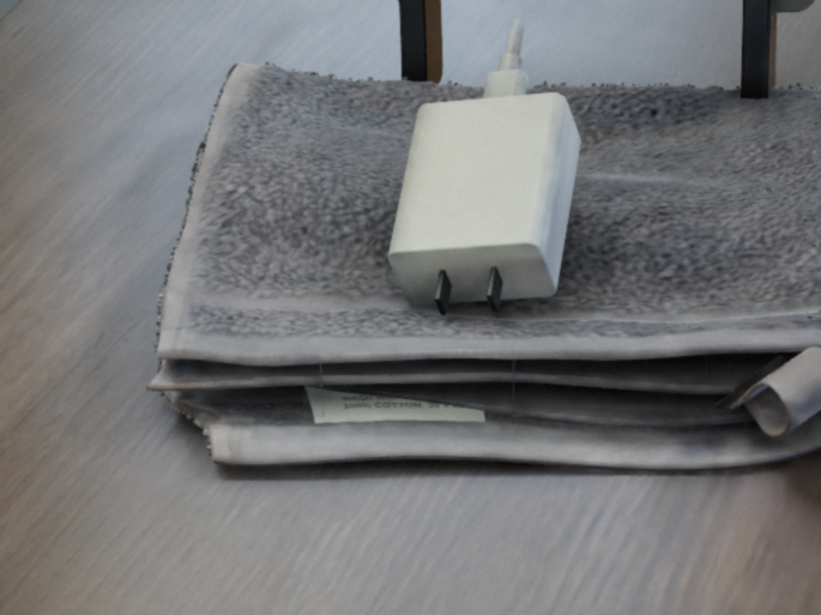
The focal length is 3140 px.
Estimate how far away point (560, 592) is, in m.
0.665
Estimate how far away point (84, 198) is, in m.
0.843
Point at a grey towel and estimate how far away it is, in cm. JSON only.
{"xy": [735, 282], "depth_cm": 75.1}
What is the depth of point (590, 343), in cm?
71.2
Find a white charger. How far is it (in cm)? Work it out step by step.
Position in the image: (495, 170)
Edges: (408, 155), (573, 182)
Size in the image = √((573 − 408)² + (182 − 155)²) = 167 px
Physical size ≈ 4.0 cm
Distance = focal length × physical size ÷ size in the image = 3140 × 4.0 ÷ 167 = 75.2 cm
